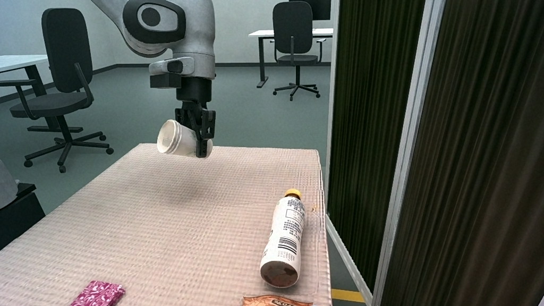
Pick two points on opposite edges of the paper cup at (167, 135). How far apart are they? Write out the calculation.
Real span: about 7.2 cm
Edges: (162, 152), (172, 120)
Span in the image = sqrt((172 - 162)^2 + (152 - 120)^2) = 34 px
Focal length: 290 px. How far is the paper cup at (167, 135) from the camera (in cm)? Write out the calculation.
Distance from the camera = focal length * real span / span in the image = 290 * 7.2 / 34 = 61.4 cm
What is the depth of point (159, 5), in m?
0.531
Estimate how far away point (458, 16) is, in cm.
55.8
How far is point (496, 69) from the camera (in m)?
0.441
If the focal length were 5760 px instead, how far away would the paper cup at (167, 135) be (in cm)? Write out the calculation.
Distance from the camera = focal length * real span / span in the image = 5760 * 7.2 / 34 = 1219.8 cm
